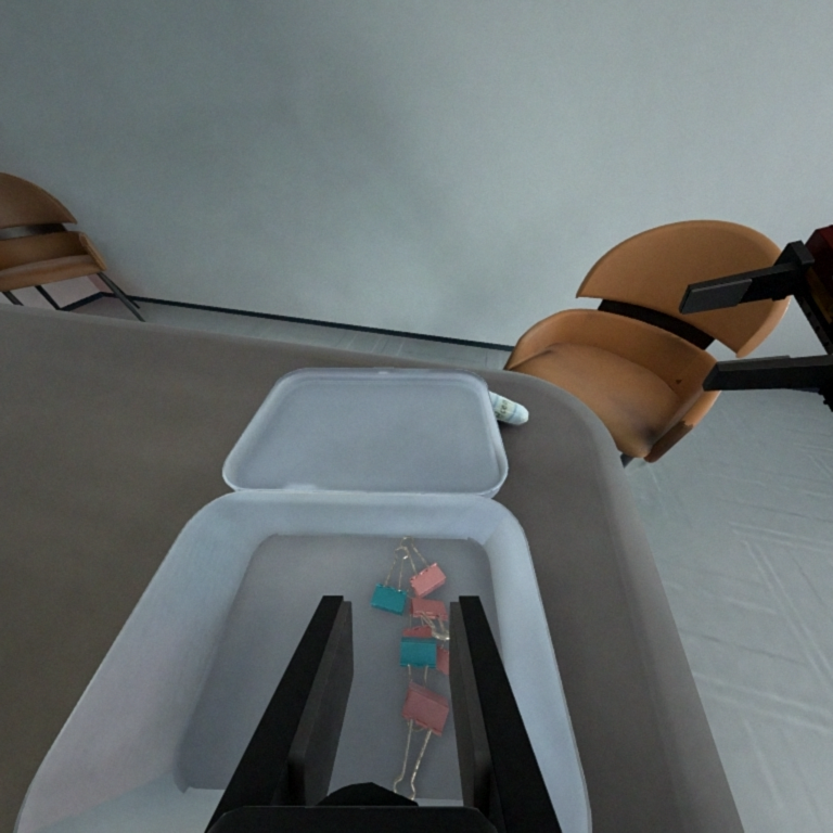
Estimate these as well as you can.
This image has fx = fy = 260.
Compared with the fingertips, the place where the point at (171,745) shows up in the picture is lower.
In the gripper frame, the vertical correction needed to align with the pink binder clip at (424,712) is 115 millimeters down.
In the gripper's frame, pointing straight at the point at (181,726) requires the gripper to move down.
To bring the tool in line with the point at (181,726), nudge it left.
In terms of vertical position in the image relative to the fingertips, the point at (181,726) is further down.
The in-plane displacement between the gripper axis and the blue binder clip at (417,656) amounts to 5 millimeters right and 98 millimeters down.
